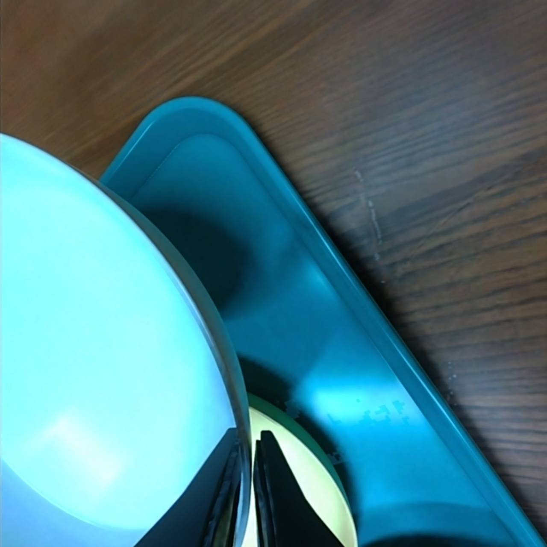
Tell me how far into the scene pixel <459, 80> sits, measured from the camera. In inches, please.
Its depth is about 4.8 in.

With pixel <488, 122> as zero, what's the depth of pixel <144, 129>, in inches?
Estimated 1.4 in.

I want to know how far pixel <80, 361> is from the camera. In inches, please.
I'd estimate 4.3 in.

I'm wondering how far pixel <144, 129> is from pixel <80, 361>. In inches, please.
That's roughly 5.0 in.

